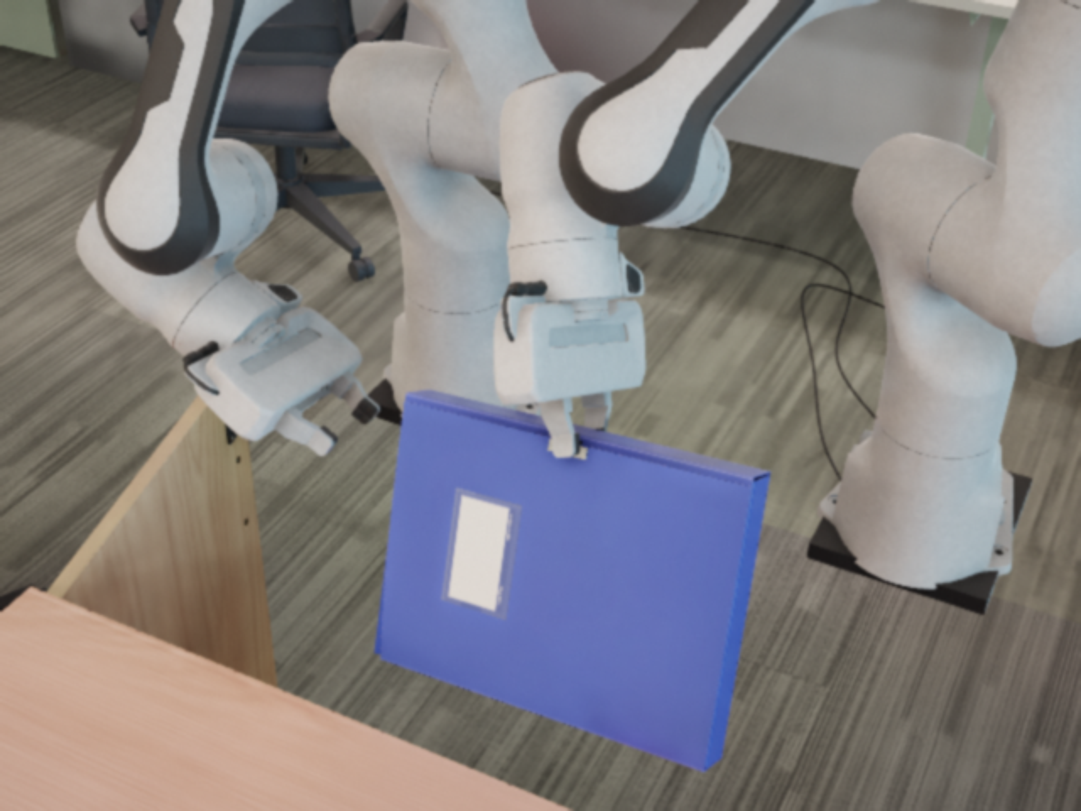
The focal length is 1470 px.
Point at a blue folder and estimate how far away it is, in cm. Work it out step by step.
Pixel: (521, 604)
Edge pixels: (530, 712), (598, 431)
Apparent span = sqrt((598 - 530)^2 + (712 - 431)^2) = 289 px
Real span ≈ 24.2 cm
Depth = focal length * real span / apparent span = 1470 * 24.2 / 289 = 123.1 cm
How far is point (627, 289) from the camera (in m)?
1.197
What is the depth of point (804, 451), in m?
3.016
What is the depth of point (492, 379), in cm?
151.9
